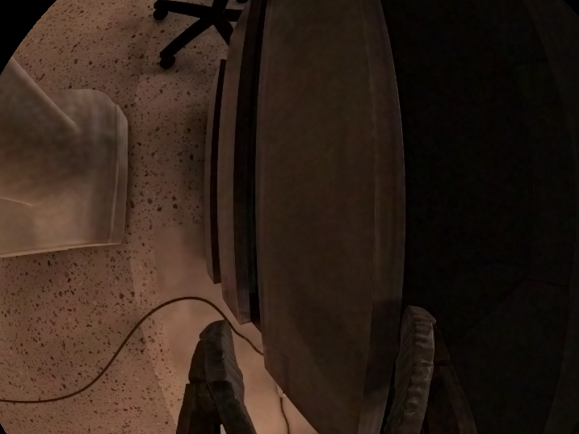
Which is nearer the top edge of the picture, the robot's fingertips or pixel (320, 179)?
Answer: Pixel (320, 179)
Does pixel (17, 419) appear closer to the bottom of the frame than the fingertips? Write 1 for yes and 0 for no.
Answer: 1
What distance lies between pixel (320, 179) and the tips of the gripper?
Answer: Approx. 3.0 inches
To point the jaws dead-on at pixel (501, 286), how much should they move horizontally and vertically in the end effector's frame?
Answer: 11.3 inches to the right, 3.7 inches down
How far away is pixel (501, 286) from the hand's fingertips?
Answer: Approx. 12.9 inches
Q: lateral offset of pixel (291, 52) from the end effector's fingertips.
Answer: 0.7 inches to the left
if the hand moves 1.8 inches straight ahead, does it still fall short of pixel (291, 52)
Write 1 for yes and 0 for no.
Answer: 1
